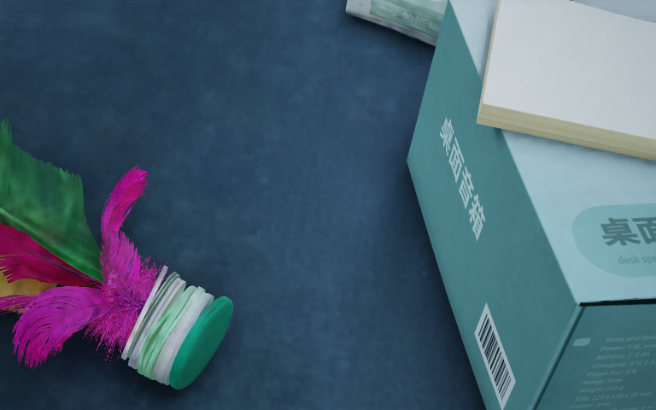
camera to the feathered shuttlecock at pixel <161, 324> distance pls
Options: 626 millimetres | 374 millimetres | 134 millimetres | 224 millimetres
374 millimetres

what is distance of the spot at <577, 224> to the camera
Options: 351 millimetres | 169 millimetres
351 millimetres

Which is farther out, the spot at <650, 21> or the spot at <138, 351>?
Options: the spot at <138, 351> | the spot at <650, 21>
the spot at <650, 21>

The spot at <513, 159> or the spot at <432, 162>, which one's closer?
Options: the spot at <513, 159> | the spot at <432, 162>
the spot at <513, 159>

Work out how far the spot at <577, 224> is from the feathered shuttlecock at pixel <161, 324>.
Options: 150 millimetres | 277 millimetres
150 millimetres

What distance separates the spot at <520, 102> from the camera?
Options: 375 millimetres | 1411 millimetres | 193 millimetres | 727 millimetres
375 millimetres

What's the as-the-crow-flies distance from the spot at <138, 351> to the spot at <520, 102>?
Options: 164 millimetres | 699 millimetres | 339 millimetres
164 millimetres

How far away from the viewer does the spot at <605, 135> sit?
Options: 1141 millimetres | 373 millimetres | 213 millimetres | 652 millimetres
373 millimetres

